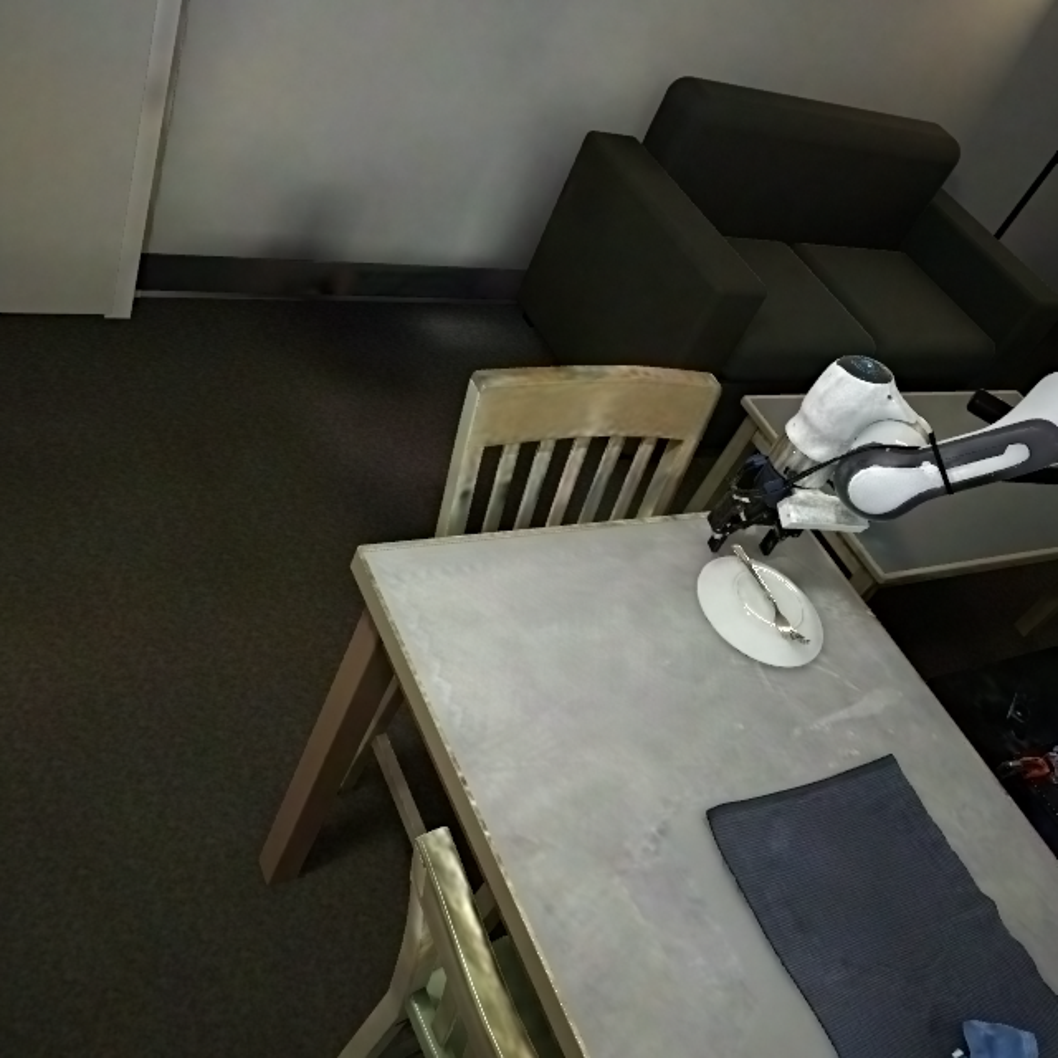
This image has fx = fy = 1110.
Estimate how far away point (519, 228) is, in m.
3.106
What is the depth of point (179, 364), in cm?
260.5
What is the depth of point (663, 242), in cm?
269.9
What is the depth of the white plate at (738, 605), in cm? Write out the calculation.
True size ≈ 19.4 cm
Opposite edges: (710, 562), (809, 661)
Apparent size = √((809 - 710)² + (661 - 562)²) = 140 px
Distance from the camera = focal length · true size / apparent size = 1110 · 19.4 / 140 = 153.8 cm
